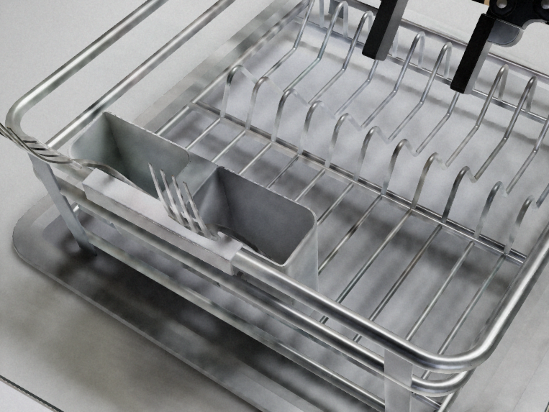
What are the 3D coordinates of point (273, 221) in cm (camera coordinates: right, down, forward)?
(-0.1, 0.9, 52.5)

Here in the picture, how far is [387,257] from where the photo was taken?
636mm

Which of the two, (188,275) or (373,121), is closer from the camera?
(188,275)

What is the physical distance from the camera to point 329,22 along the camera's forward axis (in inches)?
32.08

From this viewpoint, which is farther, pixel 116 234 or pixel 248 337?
pixel 116 234

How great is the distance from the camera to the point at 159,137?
53.0 cm

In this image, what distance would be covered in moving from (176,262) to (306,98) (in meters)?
0.226

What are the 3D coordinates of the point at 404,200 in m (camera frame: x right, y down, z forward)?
(0.091, -0.004, 0.639)

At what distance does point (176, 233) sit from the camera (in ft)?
1.594

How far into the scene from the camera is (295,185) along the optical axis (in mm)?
682

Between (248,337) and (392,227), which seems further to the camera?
(392,227)

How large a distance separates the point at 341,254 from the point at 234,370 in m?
0.121

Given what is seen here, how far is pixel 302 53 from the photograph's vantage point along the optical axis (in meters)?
0.786

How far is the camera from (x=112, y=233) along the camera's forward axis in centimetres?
65.0

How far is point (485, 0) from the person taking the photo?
3.856ft

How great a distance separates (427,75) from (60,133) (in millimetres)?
306

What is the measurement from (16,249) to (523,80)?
0.432 meters

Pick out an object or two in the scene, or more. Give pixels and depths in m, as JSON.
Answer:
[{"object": "metal dish rack", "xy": [393, 364], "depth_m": 0.462}, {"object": "large steel fork", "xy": [78, 163], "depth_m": 0.453}, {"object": "small steel fork", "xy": [197, 227], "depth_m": 0.431}]
